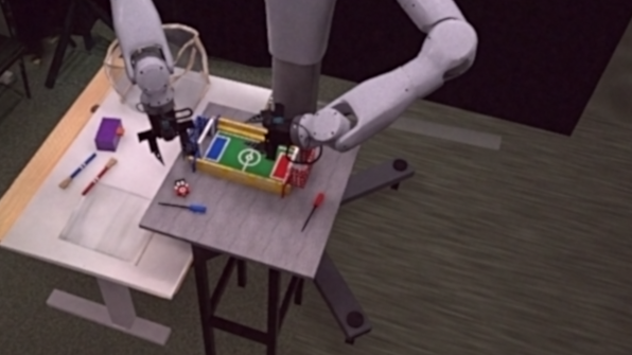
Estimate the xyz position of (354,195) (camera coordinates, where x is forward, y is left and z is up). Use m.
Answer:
(2.537, -0.140, -0.067)

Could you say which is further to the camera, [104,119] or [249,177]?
[104,119]

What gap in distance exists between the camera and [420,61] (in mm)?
1498

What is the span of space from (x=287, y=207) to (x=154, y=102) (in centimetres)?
42.5

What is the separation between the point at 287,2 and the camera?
1705mm

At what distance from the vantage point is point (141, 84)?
1508 mm

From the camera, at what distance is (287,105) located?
2.00 m

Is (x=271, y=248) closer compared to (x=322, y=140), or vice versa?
(x=322, y=140)

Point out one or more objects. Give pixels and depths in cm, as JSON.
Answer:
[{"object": "table", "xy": [281, 242], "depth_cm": 164.6}]

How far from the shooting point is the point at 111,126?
6.536 feet

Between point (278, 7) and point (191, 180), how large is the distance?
49.4cm

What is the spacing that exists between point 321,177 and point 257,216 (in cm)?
21.0

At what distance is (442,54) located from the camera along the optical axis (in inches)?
58.16

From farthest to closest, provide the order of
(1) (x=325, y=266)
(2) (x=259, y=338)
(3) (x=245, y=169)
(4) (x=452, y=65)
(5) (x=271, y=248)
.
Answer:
1. (1) (x=325, y=266)
2. (2) (x=259, y=338)
3. (3) (x=245, y=169)
4. (5) (x=271, y=248)
5. (4) (x=452, y=65)

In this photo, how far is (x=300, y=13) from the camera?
1.72m

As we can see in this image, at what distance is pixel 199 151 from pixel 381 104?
52.7cm

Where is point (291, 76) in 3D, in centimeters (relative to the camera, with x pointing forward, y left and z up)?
(191.6, 7.1, 28.2)

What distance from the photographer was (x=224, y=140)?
72.10 inches
